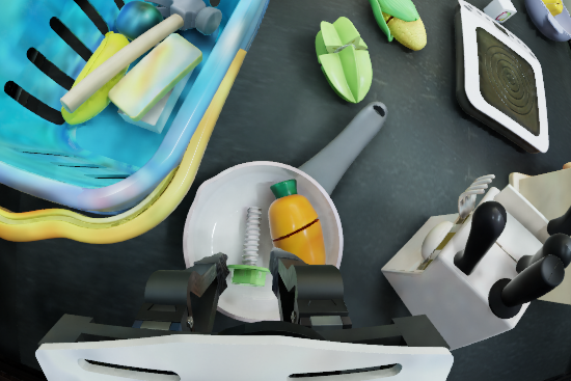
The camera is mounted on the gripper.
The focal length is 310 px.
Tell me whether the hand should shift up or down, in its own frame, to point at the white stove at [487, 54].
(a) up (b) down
(a)
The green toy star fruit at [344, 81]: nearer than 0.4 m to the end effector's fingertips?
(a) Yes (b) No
(a)
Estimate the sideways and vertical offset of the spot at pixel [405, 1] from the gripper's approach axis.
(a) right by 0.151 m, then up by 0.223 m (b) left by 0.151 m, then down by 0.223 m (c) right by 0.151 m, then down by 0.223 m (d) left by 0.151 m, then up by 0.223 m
(a)
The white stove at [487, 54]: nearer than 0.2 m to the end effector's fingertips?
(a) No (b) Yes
(a)
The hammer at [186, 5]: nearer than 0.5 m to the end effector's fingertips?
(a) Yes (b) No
(a)
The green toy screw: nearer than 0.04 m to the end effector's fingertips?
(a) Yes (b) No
(a)
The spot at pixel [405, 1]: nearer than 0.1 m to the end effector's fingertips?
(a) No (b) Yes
(a)
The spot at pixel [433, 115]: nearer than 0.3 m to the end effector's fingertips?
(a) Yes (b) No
(a)
